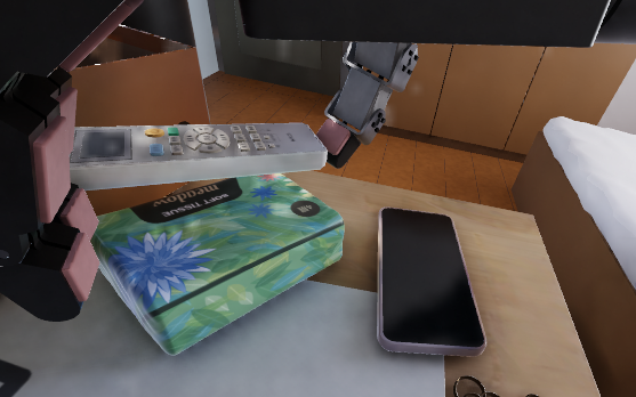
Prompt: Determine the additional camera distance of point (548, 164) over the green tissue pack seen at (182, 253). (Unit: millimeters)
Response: 1148 mm

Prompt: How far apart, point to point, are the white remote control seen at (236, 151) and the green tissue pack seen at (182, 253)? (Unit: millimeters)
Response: 70 mm

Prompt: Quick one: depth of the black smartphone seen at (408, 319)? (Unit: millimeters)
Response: 227 mm

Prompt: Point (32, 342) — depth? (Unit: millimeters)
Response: 242 mm

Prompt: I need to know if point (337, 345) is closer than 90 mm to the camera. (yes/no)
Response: No

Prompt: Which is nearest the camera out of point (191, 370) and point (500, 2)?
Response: Point (500, 2)

